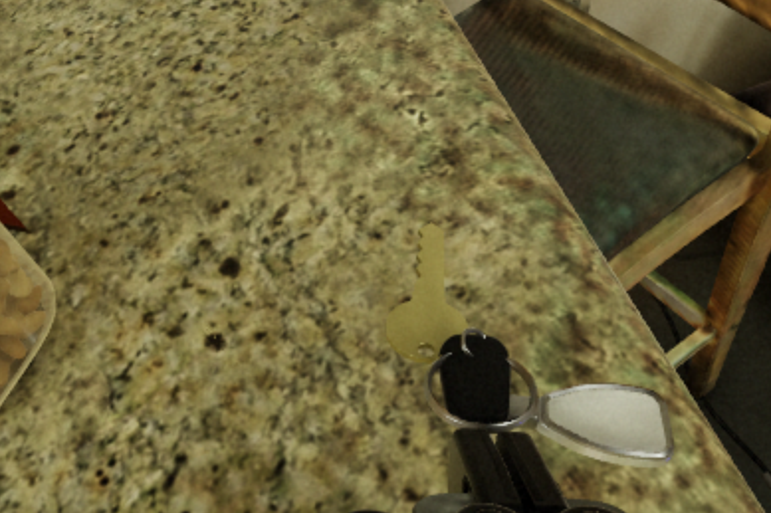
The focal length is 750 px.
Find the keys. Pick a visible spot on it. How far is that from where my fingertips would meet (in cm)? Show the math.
Where the fingertips would meet: at (487, 469), depth ≈ 16.7 cm
Keys: at (589, 418), depth ≈ 18.0 cm
Forward = object depth - fingertip depth = 18.0 - 16.7 = 1.3 cm
Right of the fingertips ≈ 2.7 cm
Down from the fingertips ≈ -1.0 cm
Straight-line distance = √(forward² + right² + down²) = √(1.3² + 2.7² + (-1.0)²) = 3.2 cm
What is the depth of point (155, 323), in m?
0.352
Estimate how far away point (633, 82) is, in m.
0.811
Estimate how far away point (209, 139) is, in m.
0.409
